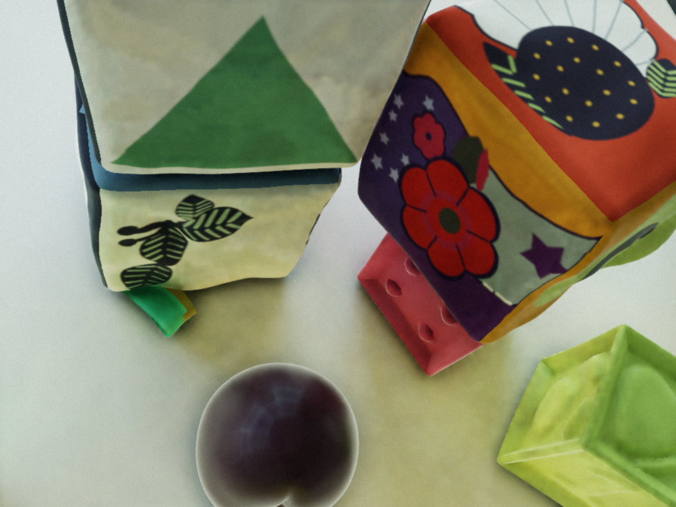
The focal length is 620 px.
Say whether the dark plum at (x=251, y=445) is located less than 0.086 metres from the camera that shot this. Yes or no?
No
how far between the dark plum at (x=251, y=445) and pixel (x=332, y=48)
Round it. Tell me briefly.
0.11 metres or so.
Which sits closer to the camera, pixel (x=191, y=435) or pixel (x=332, y=48), in this frame? Answer in a sentence.
I'd say pixel (x=332, y=48).
Report the depth value at pixel (x=369, y=276). Round it. Tell me briefly.
Around 0.27 metres.
Estimate depth: pixel (x=315, y=379). Round it. Tell me briefly.
About 0.20 metres from the camera.
